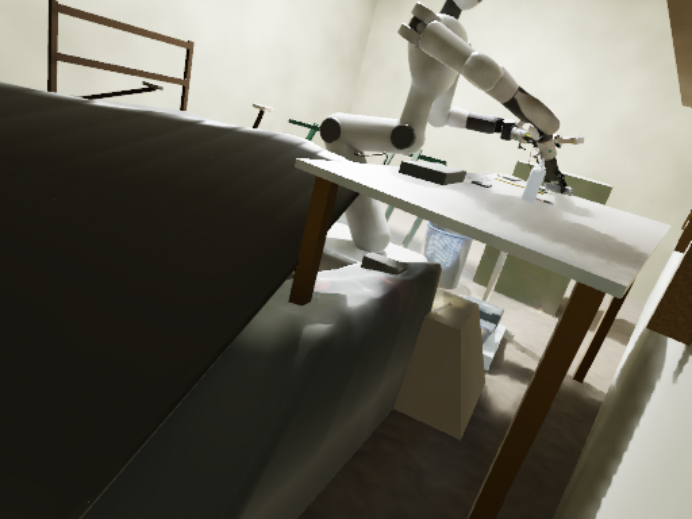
From the lens, point (538, 400) is about 0.73 m away.
Given point (530, 104) and the white squeeze bottle @ (531, 196), the farther one from the lens is point (530, 104).
Point (457, 3) sits 1.64 m from the camera.
Checking point (507, 104) against point (414, 170), the one with less depth is point (414, 170).
Measured from the camera, point (425, 31) is 1.48 m away.
